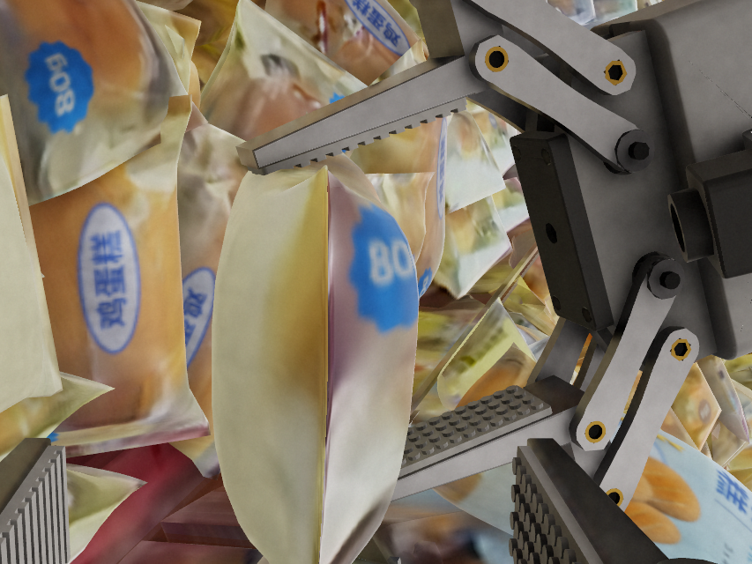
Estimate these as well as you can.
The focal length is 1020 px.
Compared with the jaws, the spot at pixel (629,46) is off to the right.
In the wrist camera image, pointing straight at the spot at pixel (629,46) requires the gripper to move up.
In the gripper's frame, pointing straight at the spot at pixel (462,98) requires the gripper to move up.
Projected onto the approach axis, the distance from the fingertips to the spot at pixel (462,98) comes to 6.7 centimetres.
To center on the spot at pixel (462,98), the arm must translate right.
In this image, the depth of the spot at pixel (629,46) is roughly 25.5 centimetres.
